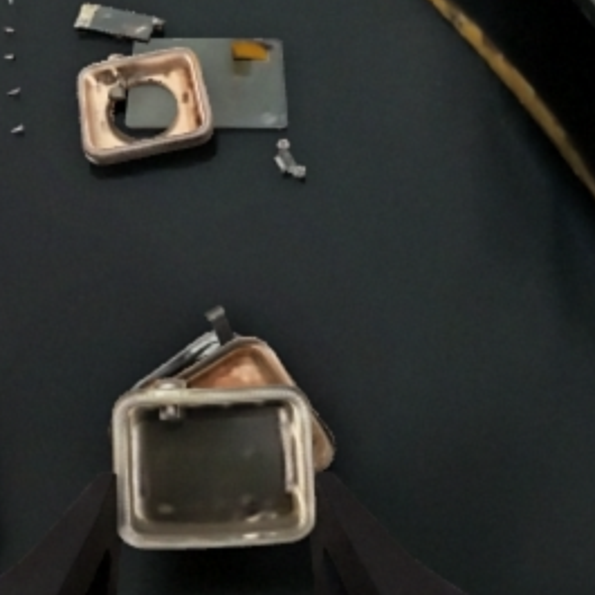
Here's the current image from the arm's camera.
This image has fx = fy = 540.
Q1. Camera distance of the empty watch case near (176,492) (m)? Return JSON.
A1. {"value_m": 0.104}

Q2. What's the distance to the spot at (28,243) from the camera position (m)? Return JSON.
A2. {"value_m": 0.140}

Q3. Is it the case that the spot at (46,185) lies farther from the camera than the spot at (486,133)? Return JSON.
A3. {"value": false}

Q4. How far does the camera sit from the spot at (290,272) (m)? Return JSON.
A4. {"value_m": 0.149}

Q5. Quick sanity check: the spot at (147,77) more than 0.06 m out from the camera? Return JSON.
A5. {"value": true}

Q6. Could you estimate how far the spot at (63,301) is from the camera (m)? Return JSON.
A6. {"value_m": 0.138}

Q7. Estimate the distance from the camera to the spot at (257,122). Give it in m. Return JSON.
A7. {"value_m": 0.155}

